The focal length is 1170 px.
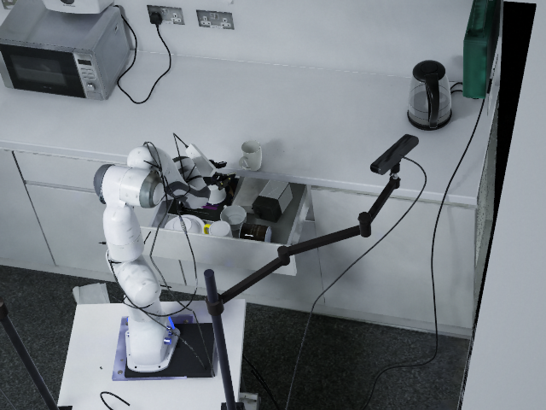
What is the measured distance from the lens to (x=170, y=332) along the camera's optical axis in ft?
12.869

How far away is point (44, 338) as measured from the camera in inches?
196.75

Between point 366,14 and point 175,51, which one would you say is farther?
point 175,51

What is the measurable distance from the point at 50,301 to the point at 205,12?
148.5cm

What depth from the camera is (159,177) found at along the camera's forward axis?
353.3cm

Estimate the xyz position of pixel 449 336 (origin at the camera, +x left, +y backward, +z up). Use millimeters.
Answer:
(-717, -4779, -536)

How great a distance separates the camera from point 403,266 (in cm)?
445.4

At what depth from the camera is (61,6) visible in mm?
4536

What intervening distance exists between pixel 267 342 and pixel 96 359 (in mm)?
1055

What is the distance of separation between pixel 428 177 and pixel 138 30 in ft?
4.463

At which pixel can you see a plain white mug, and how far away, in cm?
(253, 163), 423.3 cm

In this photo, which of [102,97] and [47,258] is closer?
[102,97]

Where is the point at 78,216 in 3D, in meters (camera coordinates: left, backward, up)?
(0.792, -4.774, -0.047)

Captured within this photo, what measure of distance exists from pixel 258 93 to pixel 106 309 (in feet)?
3.454

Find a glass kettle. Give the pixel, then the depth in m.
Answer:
[431, 87], 4.134 m

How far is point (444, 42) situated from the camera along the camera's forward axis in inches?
171.02

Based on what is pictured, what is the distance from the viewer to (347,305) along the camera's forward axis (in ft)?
15.547

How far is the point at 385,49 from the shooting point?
444.4 centimetres

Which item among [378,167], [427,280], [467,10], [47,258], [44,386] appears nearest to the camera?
[378,167]
